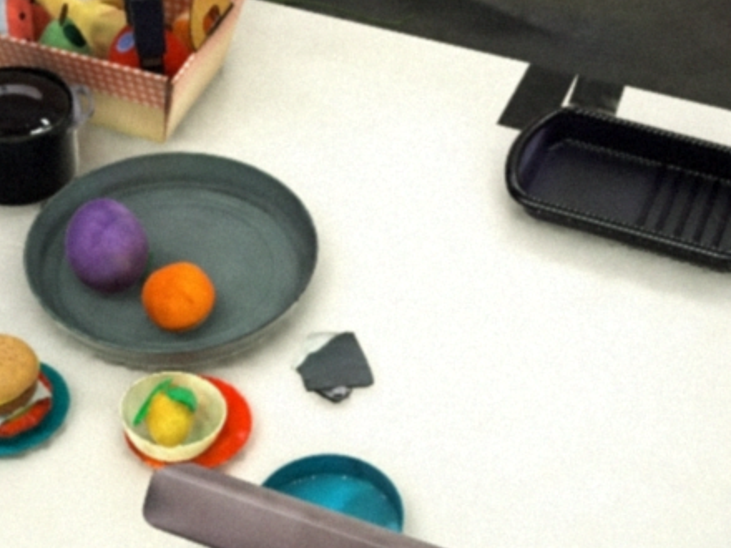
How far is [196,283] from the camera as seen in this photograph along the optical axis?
53.09 inches

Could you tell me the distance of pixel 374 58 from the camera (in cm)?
165.6

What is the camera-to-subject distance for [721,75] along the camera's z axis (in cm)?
289.6

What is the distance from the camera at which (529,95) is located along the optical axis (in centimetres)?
161.8

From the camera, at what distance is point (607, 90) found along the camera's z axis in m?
1.627

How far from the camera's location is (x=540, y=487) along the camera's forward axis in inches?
49.89

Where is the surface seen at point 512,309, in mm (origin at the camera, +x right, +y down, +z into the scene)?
(125, 30, 1404)

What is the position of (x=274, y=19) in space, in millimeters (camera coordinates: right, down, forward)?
(-94, -265, 1701)

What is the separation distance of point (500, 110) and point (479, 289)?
0.826 feet

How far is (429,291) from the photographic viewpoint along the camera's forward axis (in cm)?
141.8

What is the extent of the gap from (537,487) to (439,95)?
19.30 inches

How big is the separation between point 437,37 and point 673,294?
1611mm

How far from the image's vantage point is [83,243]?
1345 millimetres

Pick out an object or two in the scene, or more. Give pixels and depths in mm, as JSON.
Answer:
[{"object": "black pot", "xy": [32, 161], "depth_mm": 1441}, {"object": "purple round toy", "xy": [125, 253], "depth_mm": 1352}, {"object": "orange fruit", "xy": [180, 306], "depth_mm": 1339}, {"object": "black baking tray", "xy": [557, 156], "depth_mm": 1548}]

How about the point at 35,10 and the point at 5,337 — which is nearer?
the point at 5,337

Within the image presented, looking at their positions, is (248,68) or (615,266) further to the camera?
(248,68)

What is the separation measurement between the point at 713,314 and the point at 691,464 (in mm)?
170

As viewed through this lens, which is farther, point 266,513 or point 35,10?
point 35,10
